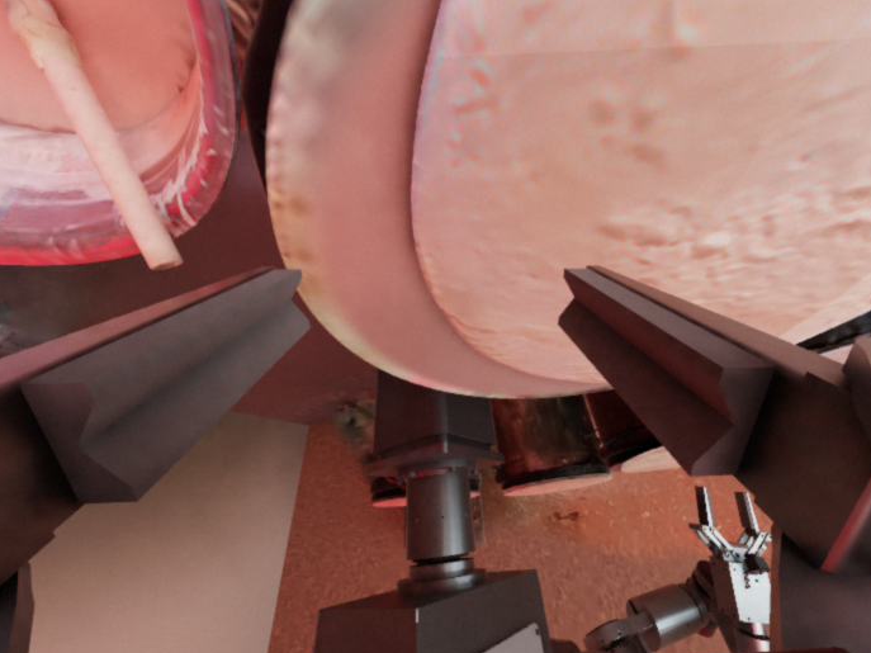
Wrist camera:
I'd like the distance from the camera to the stirring utensil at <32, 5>. Report lengths in inches.
9.5 inches
I'd like the distance from the camera to the spot at <391, 189>. Report lengths in inches.
4.9 inches
I'd like the distance from the camera to the spot at <493, 255>. Report lengths in inches.
5.8 inches
I'd like the distance from the camera to the spot at <405, 138>. Report lengths in inches.
4.3 inches
does the gripper's pointing line pass within 1 inch of the spot at <405, 138>
Return a boolean.
False
